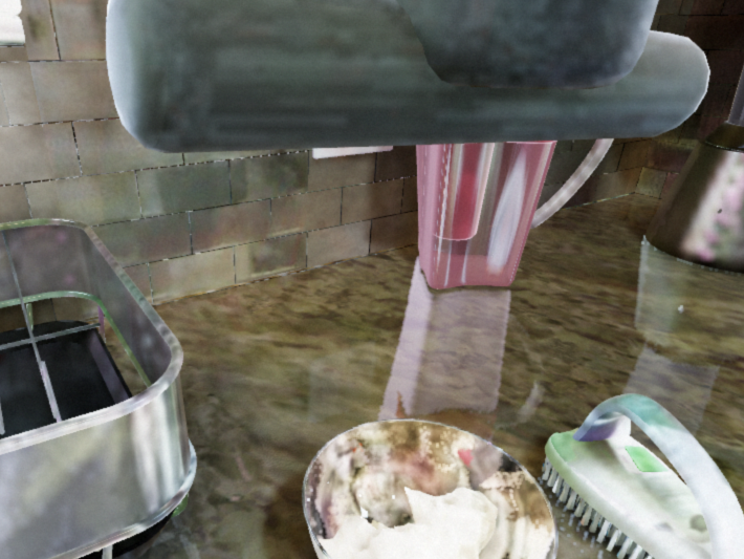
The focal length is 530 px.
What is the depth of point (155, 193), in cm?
53.5
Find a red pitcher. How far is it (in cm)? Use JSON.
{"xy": [457, 230], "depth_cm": 57.8}
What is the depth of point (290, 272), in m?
0.67
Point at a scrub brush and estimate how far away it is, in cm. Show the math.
Pixel: (671, 516)
Edge pixels: (619, 545), (713, 460)
Size in the image = √((713 - 619)² + (545 - 460)²) = 127 px
Real size ≈ 7.2 cm
Depth = focal length · real size / size in the image = 530 · 7.2 / 127 = 30.0 cm
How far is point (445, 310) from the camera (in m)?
0.57
